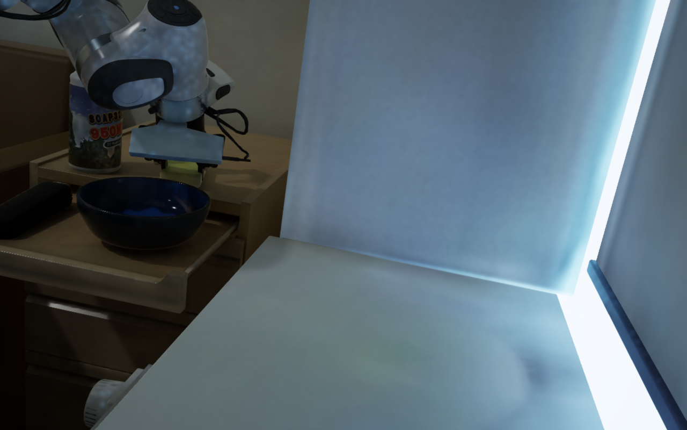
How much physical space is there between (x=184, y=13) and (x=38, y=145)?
664 mm

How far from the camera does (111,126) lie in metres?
1.10

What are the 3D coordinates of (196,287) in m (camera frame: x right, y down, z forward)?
(-0.247, 0.122, 1.106)

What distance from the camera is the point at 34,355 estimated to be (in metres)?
1.20

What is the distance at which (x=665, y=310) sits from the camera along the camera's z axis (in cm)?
52.7

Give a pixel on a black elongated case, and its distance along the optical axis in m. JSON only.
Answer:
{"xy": [31, 207], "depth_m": 0.958}

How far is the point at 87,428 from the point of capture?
48.42 inches

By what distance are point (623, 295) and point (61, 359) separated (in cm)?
97.8

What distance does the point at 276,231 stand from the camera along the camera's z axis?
130.5 cm

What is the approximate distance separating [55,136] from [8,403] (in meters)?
0.57

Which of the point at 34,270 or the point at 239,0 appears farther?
the point at 239,0

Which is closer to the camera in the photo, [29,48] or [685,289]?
[685,289]

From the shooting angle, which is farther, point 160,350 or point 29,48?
point 29,48

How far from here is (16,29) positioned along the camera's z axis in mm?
1662

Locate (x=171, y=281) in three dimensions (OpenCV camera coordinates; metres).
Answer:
(-0.217, 0.084, 0.831)

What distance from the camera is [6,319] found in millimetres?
1273

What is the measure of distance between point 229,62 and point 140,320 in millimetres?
711

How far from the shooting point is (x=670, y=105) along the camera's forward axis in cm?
60.9

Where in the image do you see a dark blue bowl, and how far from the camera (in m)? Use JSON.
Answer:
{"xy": [182, 204], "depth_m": 1.032}
